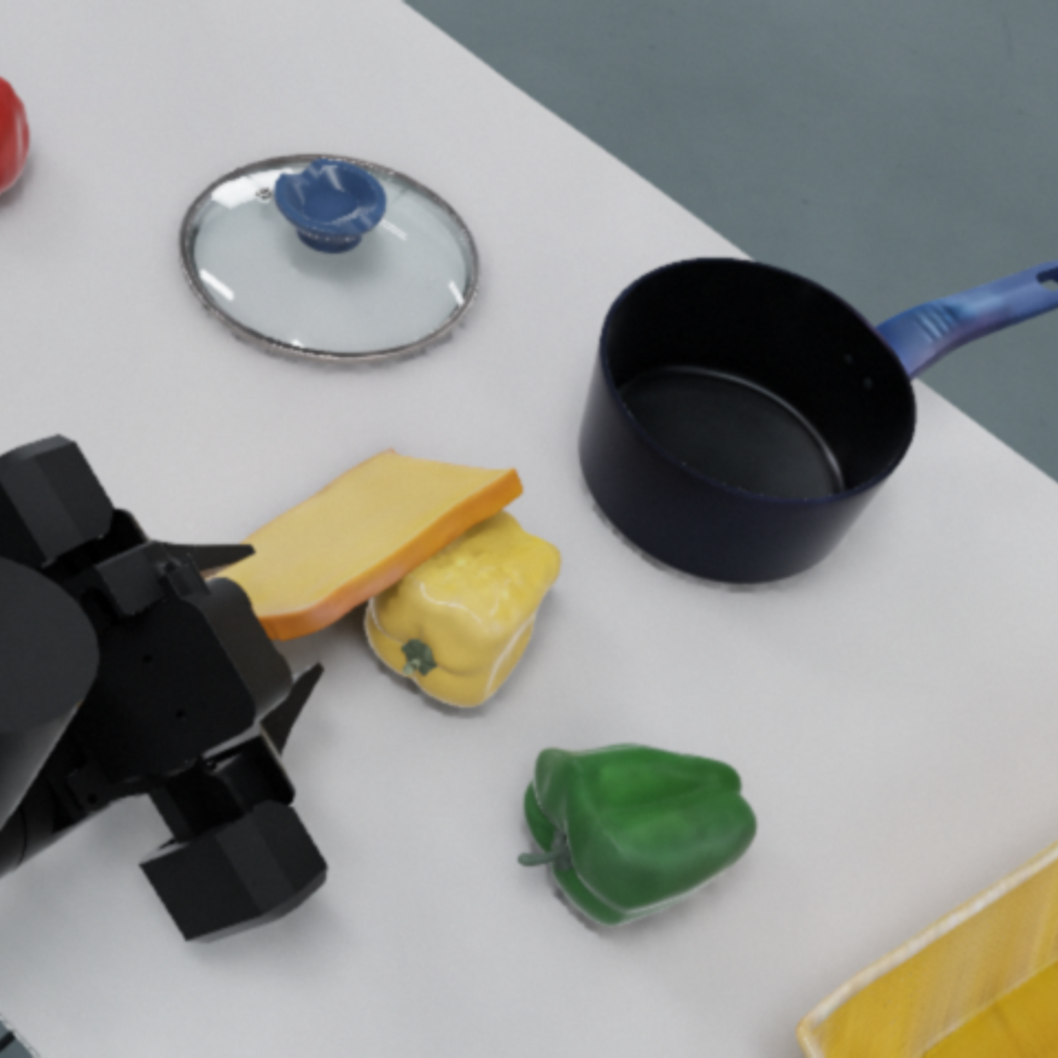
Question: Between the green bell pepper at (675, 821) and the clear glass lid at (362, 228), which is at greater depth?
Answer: the clear glass lid

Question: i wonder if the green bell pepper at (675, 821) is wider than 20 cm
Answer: no

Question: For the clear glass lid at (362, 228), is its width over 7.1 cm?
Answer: yes

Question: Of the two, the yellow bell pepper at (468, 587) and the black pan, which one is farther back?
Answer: the black pan

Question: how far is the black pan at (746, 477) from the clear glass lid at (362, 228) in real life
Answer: about 25.7 cm

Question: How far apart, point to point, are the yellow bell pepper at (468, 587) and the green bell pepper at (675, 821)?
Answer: about 13.8 cm

